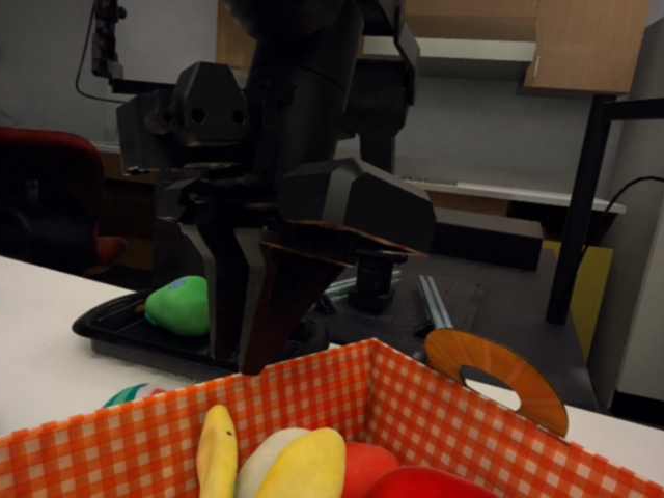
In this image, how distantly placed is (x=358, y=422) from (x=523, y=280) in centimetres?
92.7

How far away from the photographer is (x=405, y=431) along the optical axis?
0.287m

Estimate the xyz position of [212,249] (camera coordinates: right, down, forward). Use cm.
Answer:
(-6.6, 0.0, 25.9)

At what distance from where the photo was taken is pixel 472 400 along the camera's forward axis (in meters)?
0.260

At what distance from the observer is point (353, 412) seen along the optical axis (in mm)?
302

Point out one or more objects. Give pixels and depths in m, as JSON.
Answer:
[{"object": "green plush", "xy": [186, 297], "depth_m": 0.490}]

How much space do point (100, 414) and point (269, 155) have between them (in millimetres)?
140

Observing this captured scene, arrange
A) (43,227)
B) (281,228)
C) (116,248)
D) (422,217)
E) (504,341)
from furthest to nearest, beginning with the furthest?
(116,248) > (43,227) > (504,341) > (281,228) > (422,217)

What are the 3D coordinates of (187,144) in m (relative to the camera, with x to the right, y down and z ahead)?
(-0.060, -0.044, 0.195)

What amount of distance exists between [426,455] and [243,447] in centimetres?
10.5

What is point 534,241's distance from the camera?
121.3 centimetres

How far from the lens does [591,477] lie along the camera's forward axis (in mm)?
216

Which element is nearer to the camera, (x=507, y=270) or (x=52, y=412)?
(x=52, y=412)

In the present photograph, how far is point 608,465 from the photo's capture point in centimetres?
21.3

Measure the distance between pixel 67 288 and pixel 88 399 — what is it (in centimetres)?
30.0

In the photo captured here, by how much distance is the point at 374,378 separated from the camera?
31.1 centimetres

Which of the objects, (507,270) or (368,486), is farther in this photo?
(507,270)

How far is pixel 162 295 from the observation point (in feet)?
1.657
